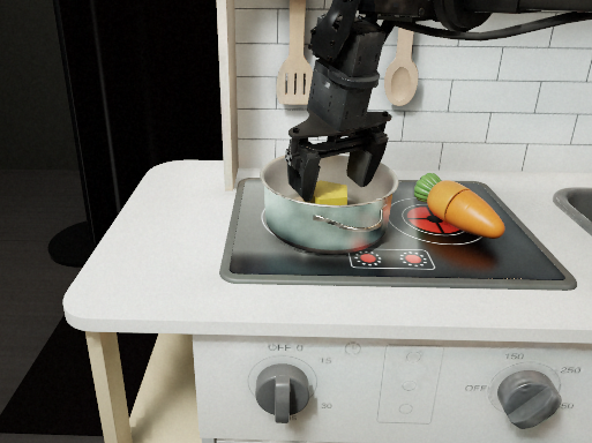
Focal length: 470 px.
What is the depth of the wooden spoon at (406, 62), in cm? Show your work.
Physical size ≈ 7.3 cm
Opposite edges: (394, 104), (413, 39)
Size in pixels = √((413 - 394)² + (104 - 39)²) = 68 px
Distance = focal length × physical size / size in pixels = 470 × 7.3 / 68 = 50.5 cm
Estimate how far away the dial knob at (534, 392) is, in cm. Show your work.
Physical size ≈ 4.0 cm
Opposite edges: (504, 411), (552, 382)
Size in pixels = √((552 - 504)² + (411 - 382)²) = 56 px
Distance = focal length × physical size / size in pixels = 470 × 4.0 / 56 = 33.6 cm
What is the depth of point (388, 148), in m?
0.564
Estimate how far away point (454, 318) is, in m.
0.330
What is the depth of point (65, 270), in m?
1.317
